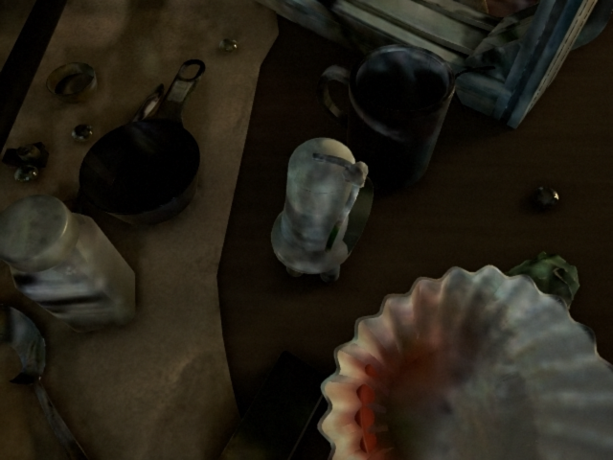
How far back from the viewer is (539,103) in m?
0.403

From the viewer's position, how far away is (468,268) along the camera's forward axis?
32.1 cm

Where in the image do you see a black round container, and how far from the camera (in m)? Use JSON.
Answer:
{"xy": [147, 182], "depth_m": 0.368}

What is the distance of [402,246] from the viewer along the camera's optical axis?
1.092 feet

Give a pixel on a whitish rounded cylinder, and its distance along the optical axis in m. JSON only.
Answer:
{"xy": [312, 187], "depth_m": 0.229}

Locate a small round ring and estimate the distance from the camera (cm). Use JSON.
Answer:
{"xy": [81, 75], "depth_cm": 43.6}

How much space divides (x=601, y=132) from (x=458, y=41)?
147mm

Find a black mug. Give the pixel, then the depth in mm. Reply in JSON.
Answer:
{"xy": [387, 78], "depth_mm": 338}

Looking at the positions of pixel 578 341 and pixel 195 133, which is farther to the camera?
pixel 195 133

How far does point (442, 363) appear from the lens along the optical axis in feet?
0.884

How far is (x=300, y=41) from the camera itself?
0.460 meters

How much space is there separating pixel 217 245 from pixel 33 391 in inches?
6.01

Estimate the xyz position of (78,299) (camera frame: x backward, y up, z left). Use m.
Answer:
(-0.262, -0.041, 0.136)

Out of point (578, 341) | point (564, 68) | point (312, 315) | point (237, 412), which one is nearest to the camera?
point (578, 341)

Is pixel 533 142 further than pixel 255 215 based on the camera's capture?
Yes

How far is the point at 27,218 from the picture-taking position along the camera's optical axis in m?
0.234

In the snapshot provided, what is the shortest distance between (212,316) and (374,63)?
215 millimetres

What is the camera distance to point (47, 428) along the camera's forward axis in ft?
0.905

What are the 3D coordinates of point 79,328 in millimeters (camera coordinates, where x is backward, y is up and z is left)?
(-296, -66, 153)

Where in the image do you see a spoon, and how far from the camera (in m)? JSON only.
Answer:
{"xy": [18, 333], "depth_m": 0.304}

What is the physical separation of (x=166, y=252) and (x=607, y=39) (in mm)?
473

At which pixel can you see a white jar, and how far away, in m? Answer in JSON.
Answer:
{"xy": [86, 275], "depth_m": 0.247}

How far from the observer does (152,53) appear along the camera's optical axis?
45.7 cm
